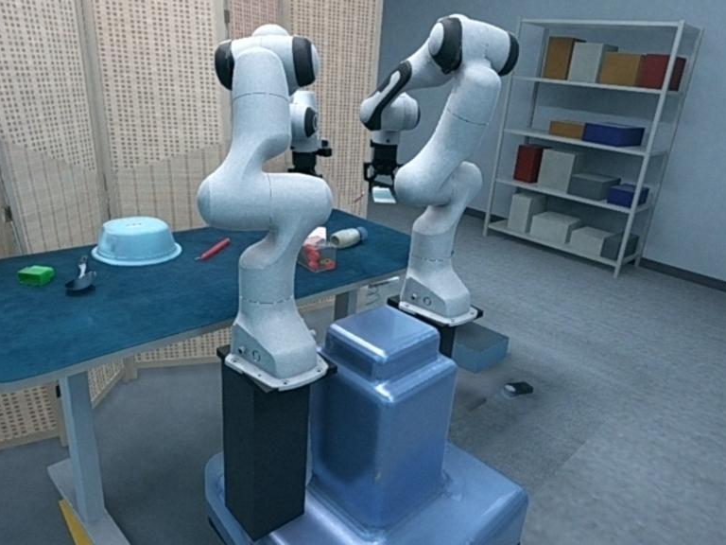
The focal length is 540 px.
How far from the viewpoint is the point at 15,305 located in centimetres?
132.2

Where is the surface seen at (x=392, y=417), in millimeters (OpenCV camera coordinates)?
(66, 315, 1163)

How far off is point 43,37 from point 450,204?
1.40 metres

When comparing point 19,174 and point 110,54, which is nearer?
point 19,174

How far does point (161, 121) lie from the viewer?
6.791 ft

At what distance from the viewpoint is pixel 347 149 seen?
282.1cm

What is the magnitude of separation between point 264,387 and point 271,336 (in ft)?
0.33

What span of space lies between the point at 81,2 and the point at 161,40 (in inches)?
10.31

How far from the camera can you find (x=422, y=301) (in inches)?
55.52

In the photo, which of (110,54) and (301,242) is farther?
(110,54)

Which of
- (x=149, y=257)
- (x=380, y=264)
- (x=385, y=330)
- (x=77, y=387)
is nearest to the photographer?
(x=385, y=330)

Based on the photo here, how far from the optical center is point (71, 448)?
1563mm

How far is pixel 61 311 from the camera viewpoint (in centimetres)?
130.7

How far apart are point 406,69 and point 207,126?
1.02m

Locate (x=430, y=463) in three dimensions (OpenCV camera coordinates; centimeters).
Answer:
(17.3, 48.3, 135.3)

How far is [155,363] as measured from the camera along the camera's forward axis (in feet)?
7.80

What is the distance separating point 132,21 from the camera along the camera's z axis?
1.94 meters
